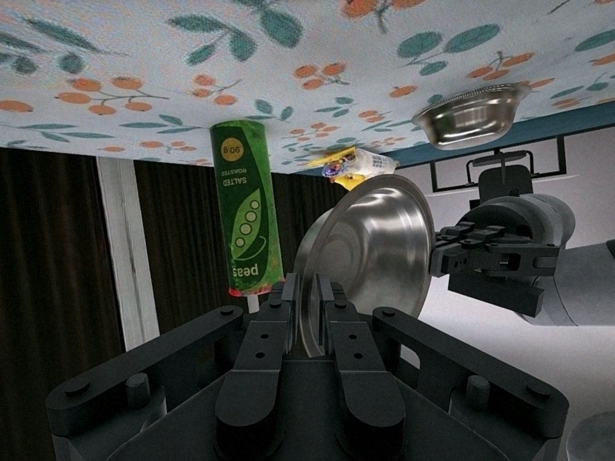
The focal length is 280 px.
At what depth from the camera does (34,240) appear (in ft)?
1.686

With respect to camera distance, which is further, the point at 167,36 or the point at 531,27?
the point at 531,27

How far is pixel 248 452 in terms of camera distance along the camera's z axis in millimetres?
54

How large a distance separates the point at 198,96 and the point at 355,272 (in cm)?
20.3

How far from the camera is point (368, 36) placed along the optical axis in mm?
191

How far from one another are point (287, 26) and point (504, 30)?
158 mm

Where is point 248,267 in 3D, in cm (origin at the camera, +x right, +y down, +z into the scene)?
(-6.6, 4.1, 32.0)

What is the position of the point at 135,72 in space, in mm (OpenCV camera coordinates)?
(-122, -112, 202)

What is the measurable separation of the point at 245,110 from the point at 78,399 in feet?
0.903

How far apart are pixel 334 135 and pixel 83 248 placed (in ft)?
1.637

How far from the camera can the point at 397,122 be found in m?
0.392

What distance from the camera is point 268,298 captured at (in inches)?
5.24

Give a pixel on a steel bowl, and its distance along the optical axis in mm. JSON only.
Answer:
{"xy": [472, 120], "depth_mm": 324}

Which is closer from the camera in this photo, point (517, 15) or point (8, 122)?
point (517, 15)

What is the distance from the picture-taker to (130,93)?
23.0 cm

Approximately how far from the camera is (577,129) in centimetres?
59.8

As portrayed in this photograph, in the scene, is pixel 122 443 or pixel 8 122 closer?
pixel 122 443

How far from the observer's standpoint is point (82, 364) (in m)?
0.526
